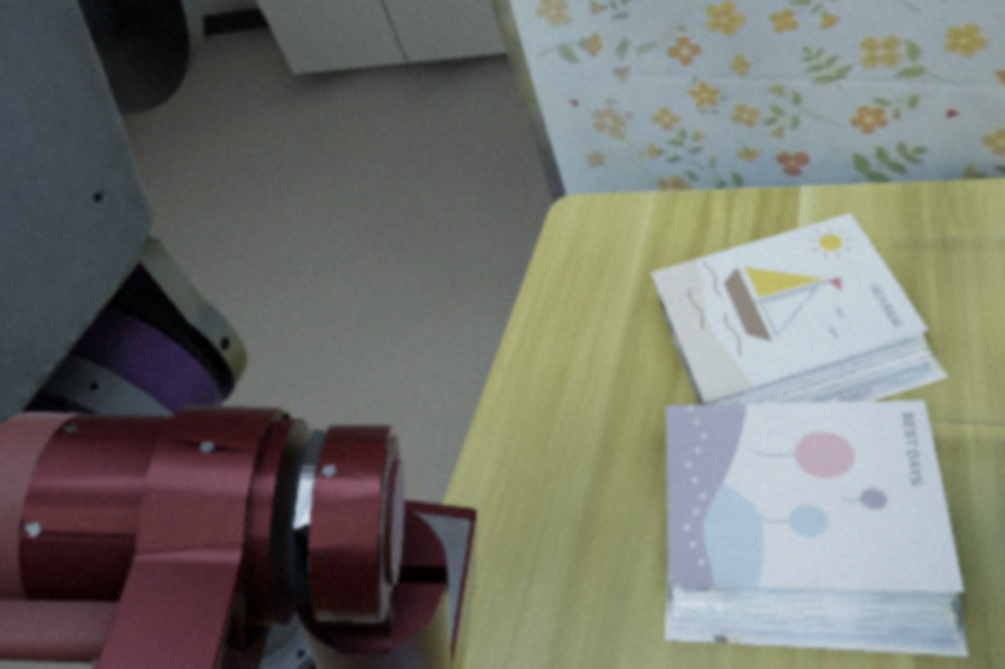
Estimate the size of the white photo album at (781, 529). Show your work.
Real size ~ 17.2 cm
Opposite edges: (667, 529), (951, 529)
Size in pixels = 951 - 667 = 284 px
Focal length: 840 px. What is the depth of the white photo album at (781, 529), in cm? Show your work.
Depth = focal length * real size / size in pixels = 840 * 17.2 / 284 = 50.9 cm
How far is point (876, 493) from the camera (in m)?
0.538
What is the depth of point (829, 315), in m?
0.652
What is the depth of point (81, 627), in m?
0.196
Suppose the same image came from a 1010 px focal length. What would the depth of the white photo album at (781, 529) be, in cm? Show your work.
Depth = focal length * real size / size in pixels = 1010 * 17.2 / 284 = 61.2 cm
